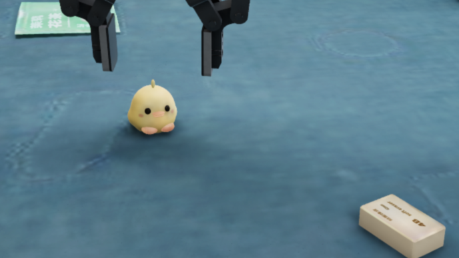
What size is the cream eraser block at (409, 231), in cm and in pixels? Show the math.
Real size ≈ 4.6 cm
Edge pixels: (368, 203), (436, 249)
Size in pixels = √((436 - 368)² + (249 - 203)²) = 82 px
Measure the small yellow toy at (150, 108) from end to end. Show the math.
Real size ≈ 3.7 cm
Edge pixels: (134, 95), (174, 127)
Size in pixels = √((174 - 134)² + (127 - 95)²) = 51 px
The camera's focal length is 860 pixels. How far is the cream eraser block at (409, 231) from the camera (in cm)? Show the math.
Depth = focal length × real size / size in pixels = 860 × 4.6 / 82 = 48.2 cm
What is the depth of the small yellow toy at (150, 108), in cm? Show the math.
Depth = focal length × real size / size in pixels = 860 × 3.7 / 51 = 62.4 cm
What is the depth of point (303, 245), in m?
0.496
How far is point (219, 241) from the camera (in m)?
0.501
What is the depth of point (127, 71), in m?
0.730
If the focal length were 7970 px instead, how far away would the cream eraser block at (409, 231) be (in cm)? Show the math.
Depth = focal length × real size / size in pixels = 7970 × 4.6 / 82 = 447.1 cm
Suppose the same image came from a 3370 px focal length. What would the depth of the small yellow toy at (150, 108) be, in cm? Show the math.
Depth = focal length × real size / size in pixels = 3370 × 3.7 / 51 = 244.5 cm
